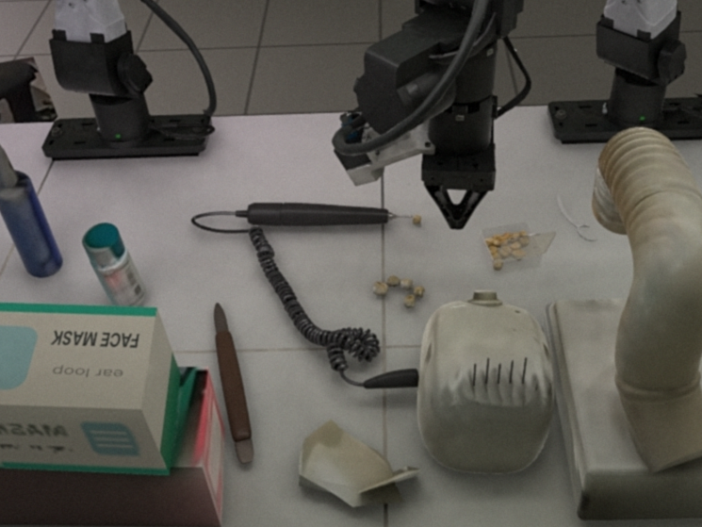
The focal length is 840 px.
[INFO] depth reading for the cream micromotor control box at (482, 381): 65 cm.
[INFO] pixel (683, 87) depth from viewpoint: 245 cm.
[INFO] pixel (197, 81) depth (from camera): 262 cm.
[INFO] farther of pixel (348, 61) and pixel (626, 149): Pixel (348, 61).
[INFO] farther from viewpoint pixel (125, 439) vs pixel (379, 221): Pixel (379, 221).
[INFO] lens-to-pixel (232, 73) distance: 265 cm.
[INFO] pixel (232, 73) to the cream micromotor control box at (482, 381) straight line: 217 cm.
